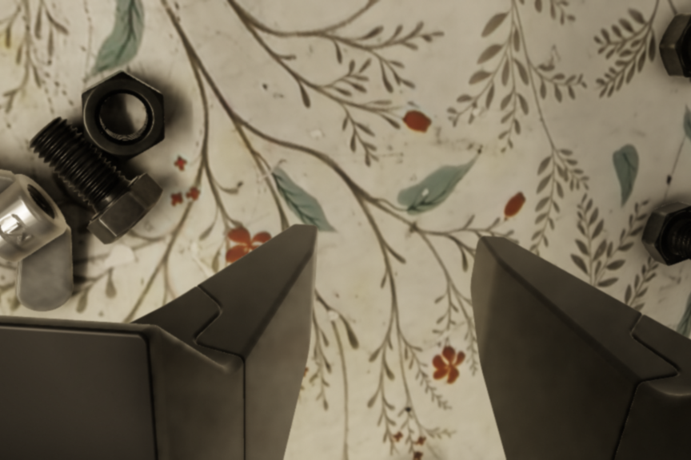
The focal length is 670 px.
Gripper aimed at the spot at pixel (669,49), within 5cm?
No.
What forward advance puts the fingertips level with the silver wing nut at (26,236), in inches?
2.1in.
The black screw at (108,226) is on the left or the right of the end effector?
Left.
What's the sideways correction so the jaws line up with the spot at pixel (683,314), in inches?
Right 5.2in.
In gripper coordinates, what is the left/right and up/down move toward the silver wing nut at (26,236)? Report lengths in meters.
Left 0.091m; down 0.022m.
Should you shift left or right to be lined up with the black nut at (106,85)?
Left.
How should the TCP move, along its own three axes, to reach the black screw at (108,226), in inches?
Left 2.8in; down 0.8in; forward 2.3in.
